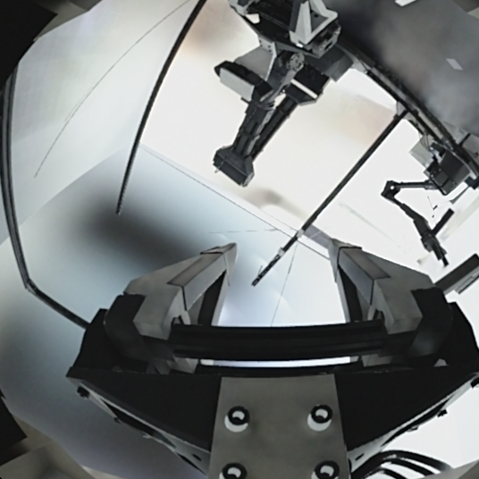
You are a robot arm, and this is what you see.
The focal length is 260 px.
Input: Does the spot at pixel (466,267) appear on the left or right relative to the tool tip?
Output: Right.
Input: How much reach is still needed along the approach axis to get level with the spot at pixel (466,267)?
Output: 10.7 cm.
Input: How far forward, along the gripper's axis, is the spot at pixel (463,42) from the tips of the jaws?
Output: 10.6 cm.
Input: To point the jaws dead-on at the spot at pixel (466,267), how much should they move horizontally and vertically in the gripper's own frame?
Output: Right by 29.1 cm and down by 11.9 cm.
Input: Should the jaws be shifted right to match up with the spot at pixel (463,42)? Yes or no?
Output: Yes.
